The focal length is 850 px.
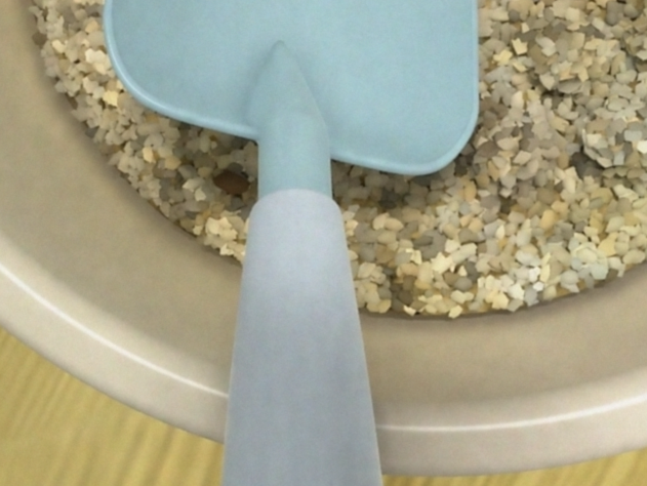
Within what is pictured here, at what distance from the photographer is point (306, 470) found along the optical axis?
0.330ft

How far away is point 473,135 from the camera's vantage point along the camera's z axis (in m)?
0.185

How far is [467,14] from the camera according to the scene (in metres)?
0.173

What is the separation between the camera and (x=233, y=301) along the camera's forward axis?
17.8 cm

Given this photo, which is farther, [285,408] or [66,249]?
[66,249]

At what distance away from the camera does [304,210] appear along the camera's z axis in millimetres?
129

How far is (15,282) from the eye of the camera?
0.134m

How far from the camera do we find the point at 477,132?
0.188 metres

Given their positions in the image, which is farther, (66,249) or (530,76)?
(530,76)

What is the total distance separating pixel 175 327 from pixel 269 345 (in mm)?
39

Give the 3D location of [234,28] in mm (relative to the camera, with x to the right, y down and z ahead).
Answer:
(-18, -42, 168)

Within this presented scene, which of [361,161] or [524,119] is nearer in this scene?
[361,161]

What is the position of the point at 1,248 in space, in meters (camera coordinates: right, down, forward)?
(-0.052, 0.001, 0.135)

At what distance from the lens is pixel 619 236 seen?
17.7cm

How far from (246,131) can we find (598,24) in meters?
0.086

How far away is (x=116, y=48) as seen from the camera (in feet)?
0.459

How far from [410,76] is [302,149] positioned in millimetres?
43

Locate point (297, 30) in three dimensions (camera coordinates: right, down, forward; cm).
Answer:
(-0.5, -4.3, 17.4)

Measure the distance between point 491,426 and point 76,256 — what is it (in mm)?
78

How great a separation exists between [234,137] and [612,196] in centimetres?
8.1

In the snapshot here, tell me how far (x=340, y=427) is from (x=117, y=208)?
10.3 cm

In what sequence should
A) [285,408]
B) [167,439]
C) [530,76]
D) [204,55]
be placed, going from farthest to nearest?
[167,439] > [530,76] > [204,55] > [285,408]

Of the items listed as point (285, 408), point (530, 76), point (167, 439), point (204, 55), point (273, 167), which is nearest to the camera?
point (285, 408)
